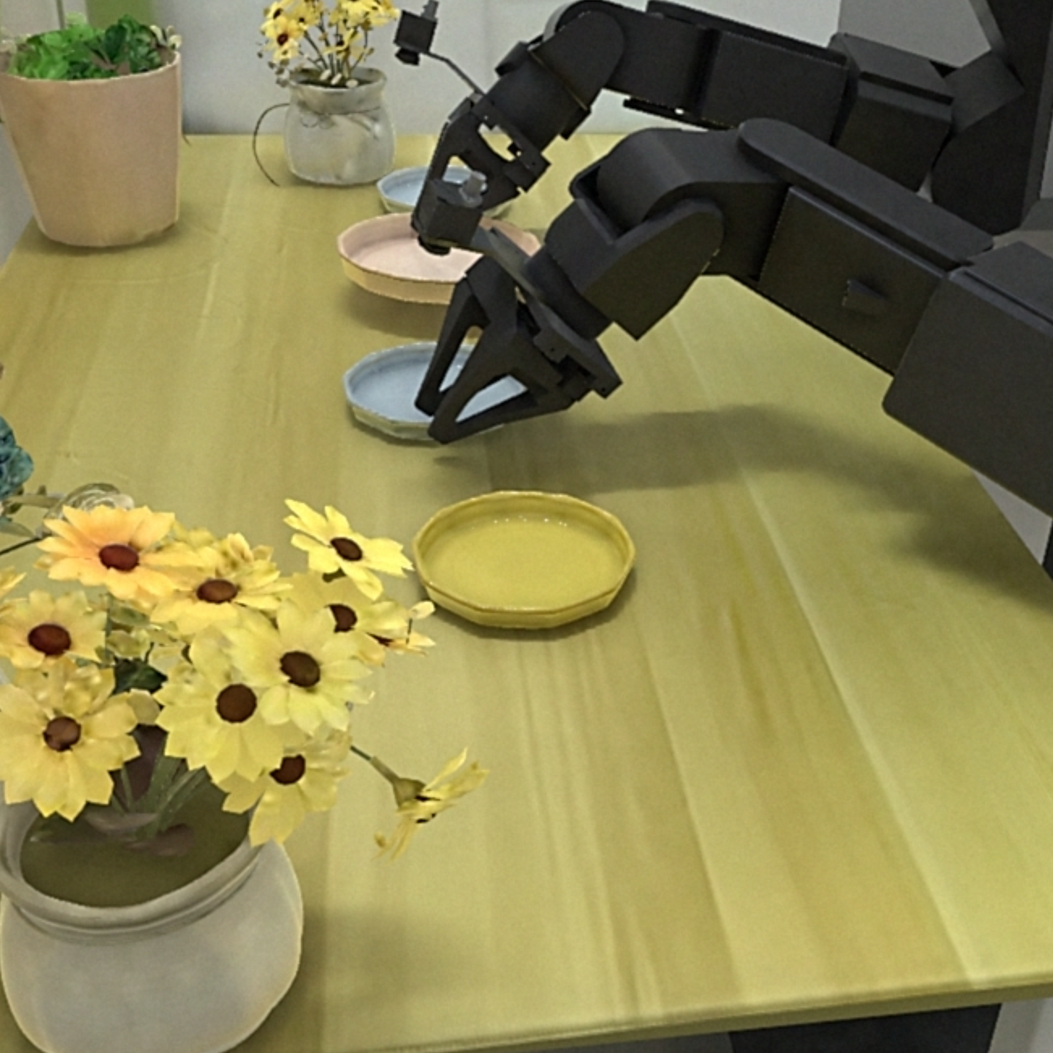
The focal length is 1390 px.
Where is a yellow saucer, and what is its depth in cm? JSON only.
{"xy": [468, 571], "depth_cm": 68.5}
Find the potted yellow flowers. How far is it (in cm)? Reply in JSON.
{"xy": [101, 882], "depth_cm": 41.7}
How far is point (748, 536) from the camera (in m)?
0.732
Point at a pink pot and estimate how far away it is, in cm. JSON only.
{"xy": [105, 160], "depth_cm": 97.6}
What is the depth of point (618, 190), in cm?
73.2
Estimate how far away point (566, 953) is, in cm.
49.1
